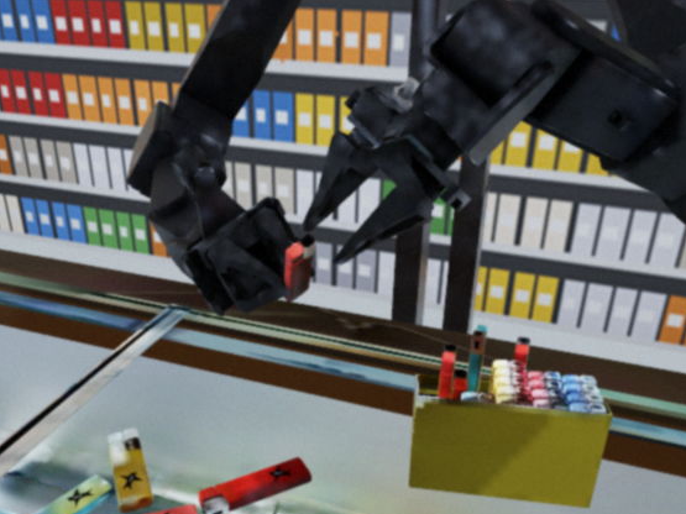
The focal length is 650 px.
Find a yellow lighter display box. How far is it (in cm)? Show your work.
Position in the image: (564, 473)
Edges: (411, 430), (603, 452)
Size in the image = sqrt((603 - 411)^2 + (452 - 430)^2) = 193 px
Physical size ≈ 13.0 cm
Depth = focal length * physical size / size in the image = 650 * 13.0 / 193 = 43.8 cm
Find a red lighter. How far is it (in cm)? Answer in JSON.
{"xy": [303, 251], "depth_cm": 46.0}
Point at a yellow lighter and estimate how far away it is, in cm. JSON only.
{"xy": [127, 451], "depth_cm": 49.4}
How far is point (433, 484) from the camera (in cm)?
47.5
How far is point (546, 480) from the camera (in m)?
0.458
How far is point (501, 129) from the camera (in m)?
0.440
